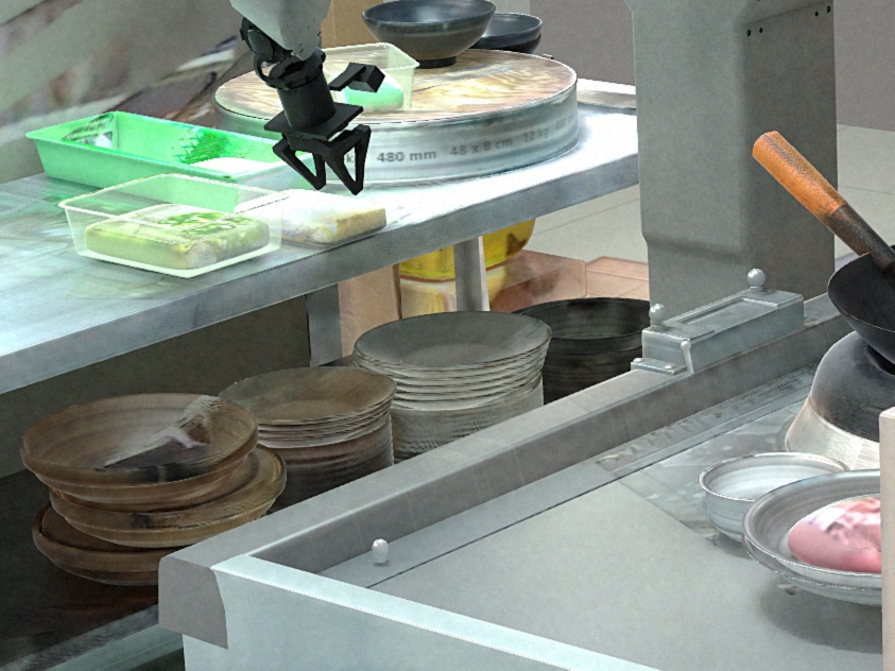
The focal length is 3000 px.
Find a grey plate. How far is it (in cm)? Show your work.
Position in the image: (395, 342)
Edge pixels: (355, 347), (552, 334)
Apparent span = √((552 − 355)² + (347 − 334)²) = 197 px
Actual span ≈ 25.1 cm
Distance = focal length × actual span / apparent span = 3000 × 25.1 / 197 = 382.2 cm
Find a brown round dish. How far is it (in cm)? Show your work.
Position in the image: (108, 467)
Edge pixels: (21, 458), (257, 438)
Apparent span = √((257 − 21)² + (458 − 438)²) = 237 px
Actual span ≈ 27.1 cm
Distance = focal length × actual span / apparent span = 3000 × 27.1 / 237 = 343.0 cm
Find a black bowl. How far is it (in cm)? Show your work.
Position in the image: (446, 31)
Edge pixels: (370, 32), (484, 32)
Apparent span = 484 − 370 = 114 px
Actual span ≈ 15.0 cm
Distance = focal length × actual span / apparent span = 3000 × 15.0 / 114 = 394.7 cm
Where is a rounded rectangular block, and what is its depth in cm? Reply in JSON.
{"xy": [332, 223], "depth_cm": 343.7}
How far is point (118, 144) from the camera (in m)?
3.940
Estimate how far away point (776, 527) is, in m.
2.491
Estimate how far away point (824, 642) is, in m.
2.353
